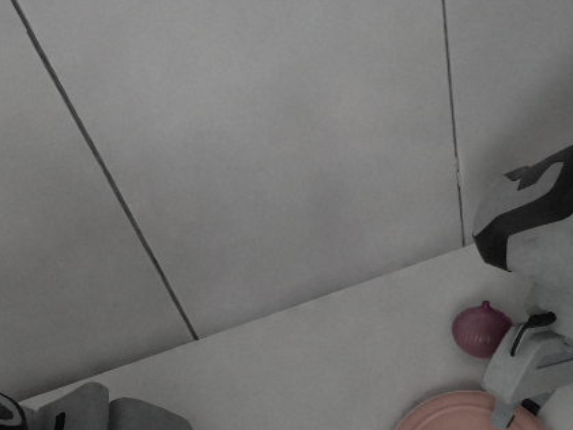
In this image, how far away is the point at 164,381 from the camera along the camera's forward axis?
102.9cm

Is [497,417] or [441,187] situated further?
[441,187]

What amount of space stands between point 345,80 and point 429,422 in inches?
15.70

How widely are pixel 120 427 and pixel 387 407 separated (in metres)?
0.445

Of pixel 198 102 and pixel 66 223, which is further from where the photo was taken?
pixel 66 223

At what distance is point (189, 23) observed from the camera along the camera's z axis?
729 millimetres

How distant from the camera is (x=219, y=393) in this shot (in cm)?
99.8

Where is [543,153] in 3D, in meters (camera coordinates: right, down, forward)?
(0.339, -0.082, 1.001)

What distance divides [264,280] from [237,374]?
0.131 meters

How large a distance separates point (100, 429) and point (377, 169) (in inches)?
19.63

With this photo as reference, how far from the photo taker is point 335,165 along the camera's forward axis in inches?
35.80

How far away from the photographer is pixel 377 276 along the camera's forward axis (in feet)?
3.534

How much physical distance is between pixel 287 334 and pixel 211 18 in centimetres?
48.0

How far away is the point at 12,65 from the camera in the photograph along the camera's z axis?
712 millimetres

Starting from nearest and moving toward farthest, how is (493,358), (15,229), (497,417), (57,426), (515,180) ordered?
(57,426) → (515,180) → (493,358) → (497,417) → (15,229)

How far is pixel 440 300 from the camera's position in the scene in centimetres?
102.6

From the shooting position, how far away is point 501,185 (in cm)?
69.5

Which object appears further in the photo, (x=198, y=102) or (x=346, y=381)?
(x=346, y=381)

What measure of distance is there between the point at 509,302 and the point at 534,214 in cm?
45.5

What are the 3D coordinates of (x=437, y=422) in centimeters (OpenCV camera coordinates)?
(17.1, 23.5, 86.4)

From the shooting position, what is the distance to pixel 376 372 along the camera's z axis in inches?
38.30

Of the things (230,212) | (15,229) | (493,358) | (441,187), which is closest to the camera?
(493,358)

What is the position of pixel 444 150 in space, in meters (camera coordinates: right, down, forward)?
(0.197, -0.081, 0.941)
